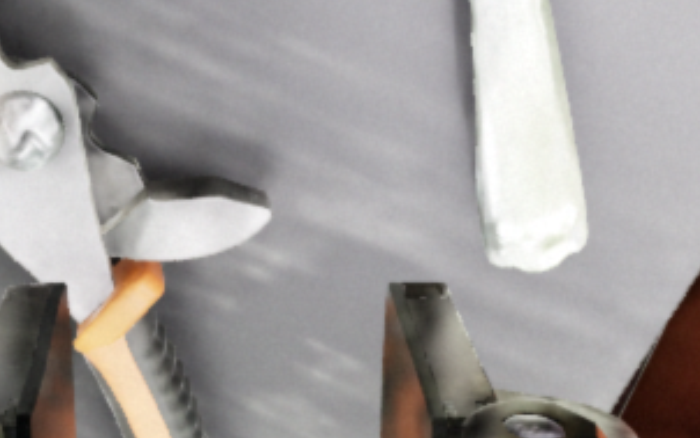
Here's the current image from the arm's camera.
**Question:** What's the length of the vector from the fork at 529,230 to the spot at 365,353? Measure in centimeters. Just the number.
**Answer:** 3.6

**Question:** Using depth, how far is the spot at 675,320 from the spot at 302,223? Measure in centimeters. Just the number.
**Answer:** 88.0

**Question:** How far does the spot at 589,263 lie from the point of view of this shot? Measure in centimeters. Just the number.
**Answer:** 23.5

